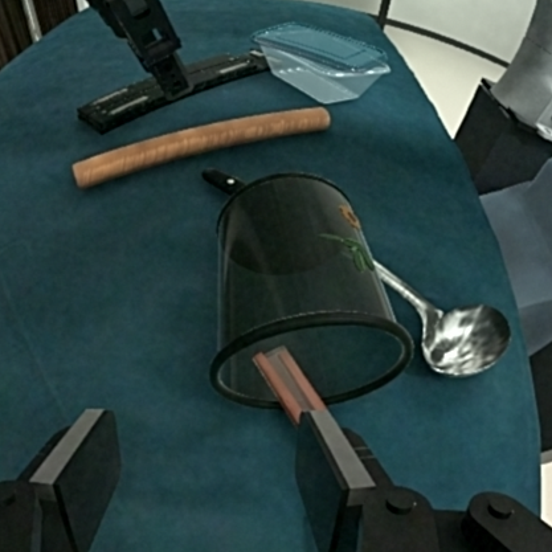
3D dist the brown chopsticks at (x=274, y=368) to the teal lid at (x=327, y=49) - 37.0 cm.
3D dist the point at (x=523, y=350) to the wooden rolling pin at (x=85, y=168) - 38.6 cm.
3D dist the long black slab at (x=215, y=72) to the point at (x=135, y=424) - 41.0 cm.
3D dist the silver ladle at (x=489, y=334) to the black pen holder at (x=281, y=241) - 17.8 cm.
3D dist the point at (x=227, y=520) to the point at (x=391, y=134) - 40.8 cm.
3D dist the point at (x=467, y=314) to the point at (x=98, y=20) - 87.7 cm.
